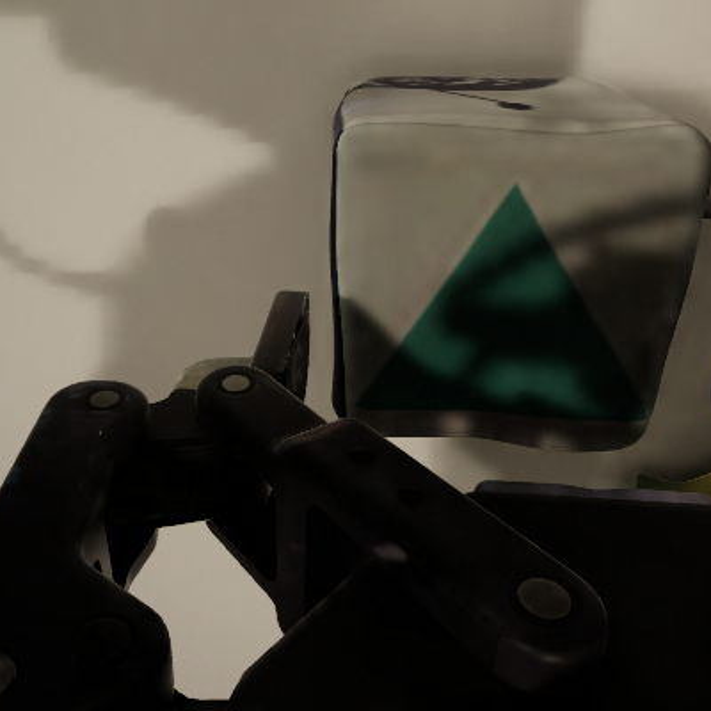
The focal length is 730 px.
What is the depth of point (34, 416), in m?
0.282
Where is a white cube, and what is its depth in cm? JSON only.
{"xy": [543, 313], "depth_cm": 16.3}
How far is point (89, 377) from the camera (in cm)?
27.2
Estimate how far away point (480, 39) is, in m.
0.212
